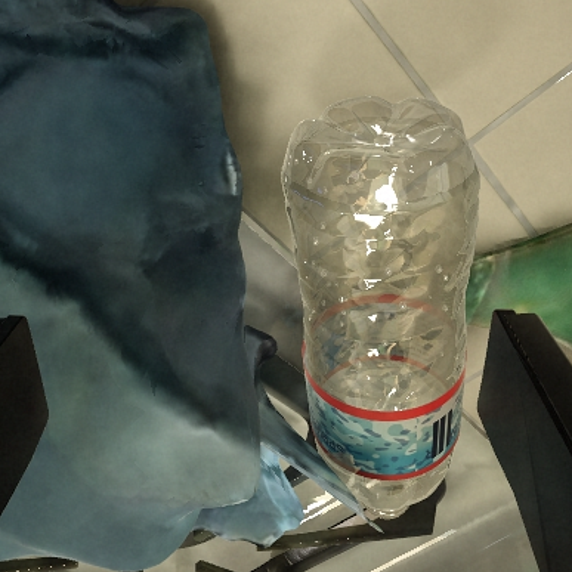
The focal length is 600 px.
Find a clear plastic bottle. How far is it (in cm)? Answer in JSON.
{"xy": [390, 272], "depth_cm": 17.2}
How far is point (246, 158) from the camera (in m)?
0.217
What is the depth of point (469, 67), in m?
0.205
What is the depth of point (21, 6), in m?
0.159
